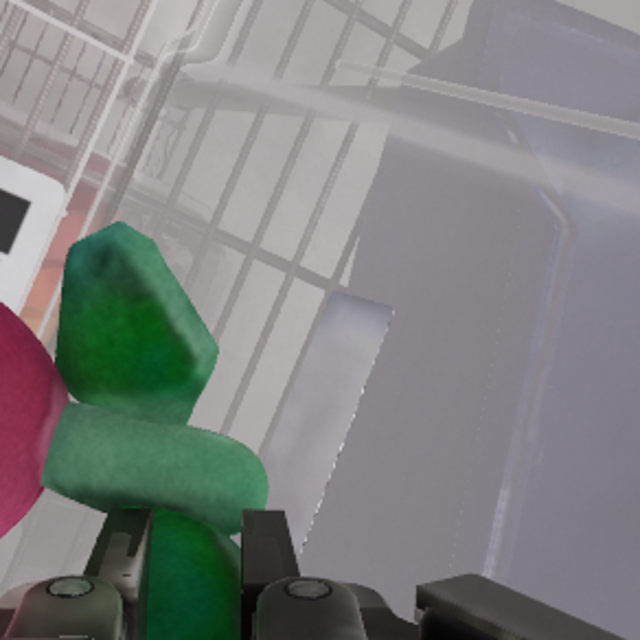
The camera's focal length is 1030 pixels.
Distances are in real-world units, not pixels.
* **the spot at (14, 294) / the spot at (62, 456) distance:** 0.187 metres
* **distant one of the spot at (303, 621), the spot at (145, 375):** The spot at (145, 375)
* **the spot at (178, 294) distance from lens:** 0.165 metres
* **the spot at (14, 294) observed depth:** 0.345 metres
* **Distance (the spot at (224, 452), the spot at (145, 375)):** 0.019 metres
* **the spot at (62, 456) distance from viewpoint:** 0.172 metres
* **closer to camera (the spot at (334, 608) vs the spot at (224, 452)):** The spot at (334, 608)
